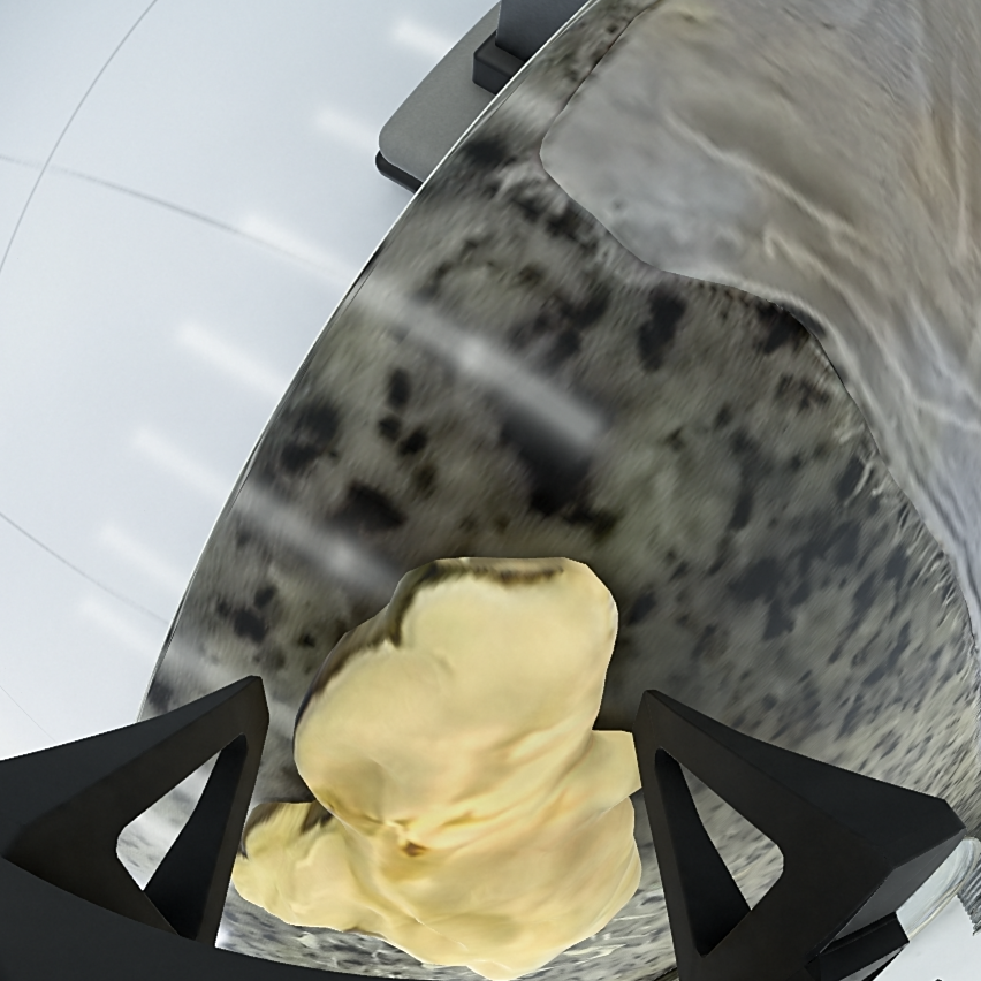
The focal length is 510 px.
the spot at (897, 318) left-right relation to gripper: right
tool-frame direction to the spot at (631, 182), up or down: up
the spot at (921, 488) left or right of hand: right
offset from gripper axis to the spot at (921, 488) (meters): 0.13 to the right; 0.05 up
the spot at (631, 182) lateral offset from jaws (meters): 0.03 to the right
